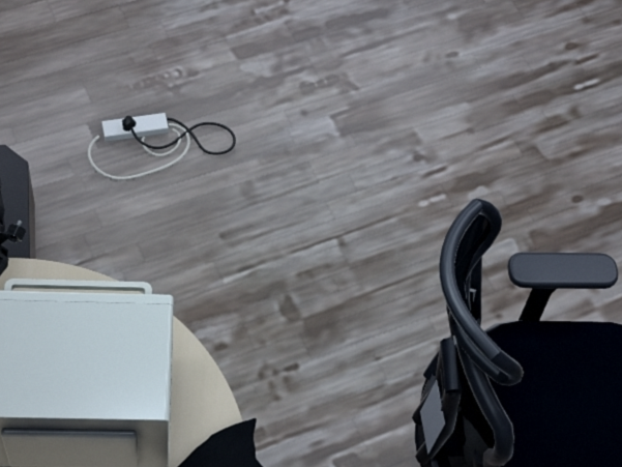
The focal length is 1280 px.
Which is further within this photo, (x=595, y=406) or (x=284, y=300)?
(x=284, y=300)

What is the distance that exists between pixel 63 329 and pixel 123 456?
27.0 centimetres

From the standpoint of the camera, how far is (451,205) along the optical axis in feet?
12.660

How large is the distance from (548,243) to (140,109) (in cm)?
129.6

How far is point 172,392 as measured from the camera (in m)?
2.652

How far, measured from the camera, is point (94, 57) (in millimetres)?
4010

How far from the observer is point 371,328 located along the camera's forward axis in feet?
11.866

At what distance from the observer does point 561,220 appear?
3.872m

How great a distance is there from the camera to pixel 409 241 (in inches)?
148.74

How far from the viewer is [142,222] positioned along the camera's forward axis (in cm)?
372.0

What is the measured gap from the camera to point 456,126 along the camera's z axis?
4012mm

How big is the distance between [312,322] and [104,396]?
1.327 m

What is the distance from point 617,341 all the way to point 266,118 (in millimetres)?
1378

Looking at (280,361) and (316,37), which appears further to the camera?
(316,37)

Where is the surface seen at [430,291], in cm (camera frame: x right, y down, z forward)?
(34.3, 16.7, 369.8)

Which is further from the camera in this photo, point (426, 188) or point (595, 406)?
point (426, 188)

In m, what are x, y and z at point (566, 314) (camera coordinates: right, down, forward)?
(0.736, 0.233, 3.706)
